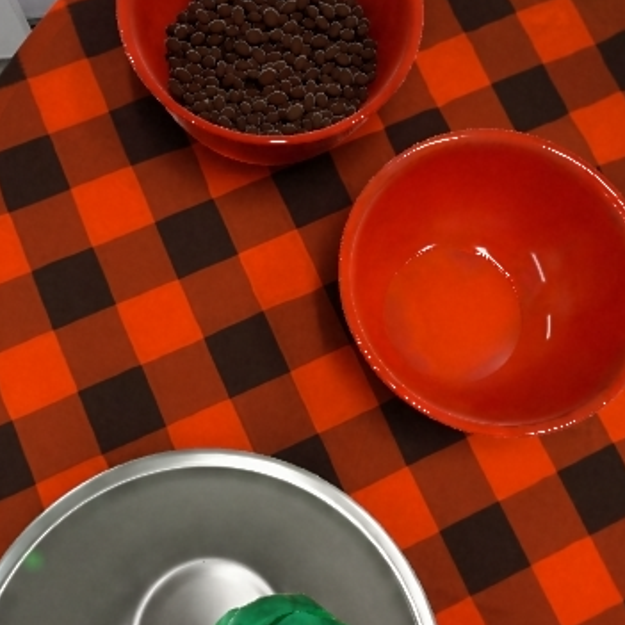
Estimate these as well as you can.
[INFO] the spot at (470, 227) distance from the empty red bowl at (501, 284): 40 mm
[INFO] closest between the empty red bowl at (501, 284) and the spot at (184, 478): the spot at (184, 478)
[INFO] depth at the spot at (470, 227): 321 mm
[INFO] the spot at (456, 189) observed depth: 308 mm
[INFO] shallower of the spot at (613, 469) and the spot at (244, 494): the spot at (244, 494)
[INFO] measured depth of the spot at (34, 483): 239 mm
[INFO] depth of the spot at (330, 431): 274 mm
